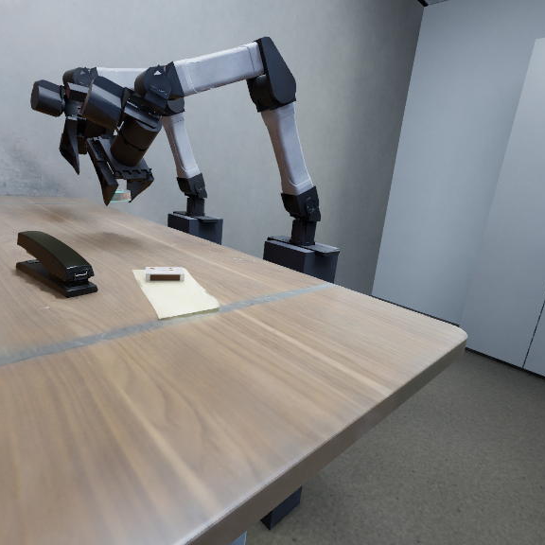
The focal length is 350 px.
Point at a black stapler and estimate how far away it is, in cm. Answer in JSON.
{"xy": [47, 268], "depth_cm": 43.8}
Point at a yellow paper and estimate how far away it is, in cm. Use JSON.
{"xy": [159, 295], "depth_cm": 45.2}
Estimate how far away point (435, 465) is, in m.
1.375
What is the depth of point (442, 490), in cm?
126.0
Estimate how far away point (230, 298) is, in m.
0.471
